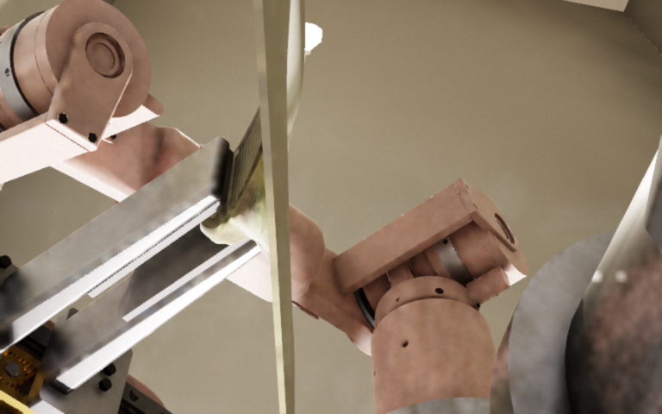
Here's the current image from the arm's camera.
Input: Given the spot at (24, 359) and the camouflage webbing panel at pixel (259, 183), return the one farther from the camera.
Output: the spot at (24, 359)
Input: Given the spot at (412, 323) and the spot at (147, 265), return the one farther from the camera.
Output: the spot at (412, 323)
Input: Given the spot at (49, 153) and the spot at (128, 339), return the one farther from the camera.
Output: the spot at (49, 153)
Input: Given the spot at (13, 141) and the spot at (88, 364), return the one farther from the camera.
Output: the spot at (13, 141)
